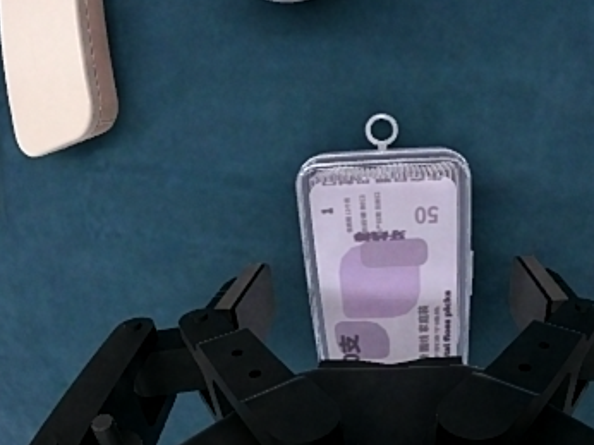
Taking depth into account, what's the distance between the beige toothbrush case located at 96,40 and the dental floss box located at 371,249? Give it in centimeters. Just the number.
Answer: 14.1
Give the depth of the dental floss box located at 371,249 relative to the camera. Give it in centimeters. Just the number.
Answer: 14.5
Work out whether the spot at pixel 349,177 or the spot at pixel 258,435 is the more distant one.
Answer: spot at pixel 349,177
